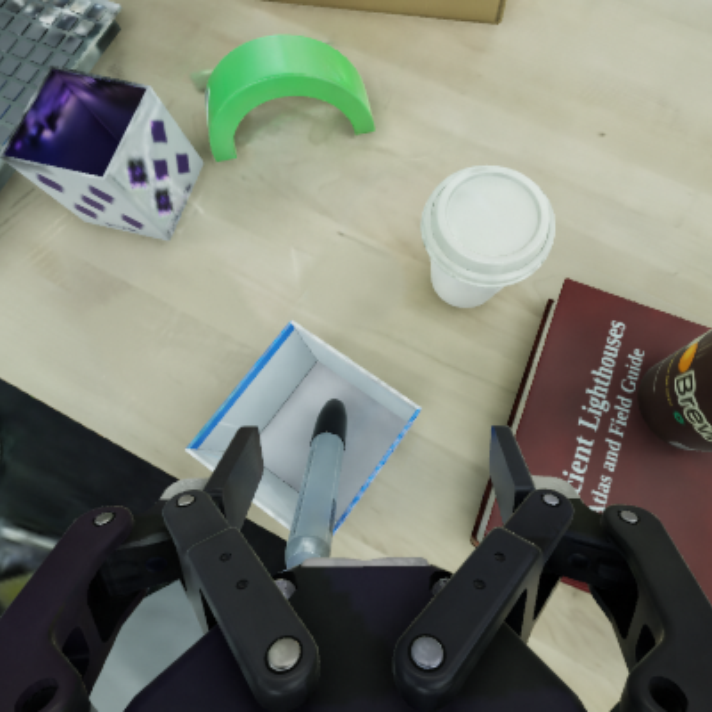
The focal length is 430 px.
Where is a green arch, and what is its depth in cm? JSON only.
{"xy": [244, 72], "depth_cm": 32.3}
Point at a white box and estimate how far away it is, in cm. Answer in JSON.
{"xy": [75, 146], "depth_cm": 34.2}
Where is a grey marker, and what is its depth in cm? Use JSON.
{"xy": [317, 486], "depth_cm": 22.5}
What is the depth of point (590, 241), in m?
0.362
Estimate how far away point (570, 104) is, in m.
0.396
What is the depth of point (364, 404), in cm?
32.7
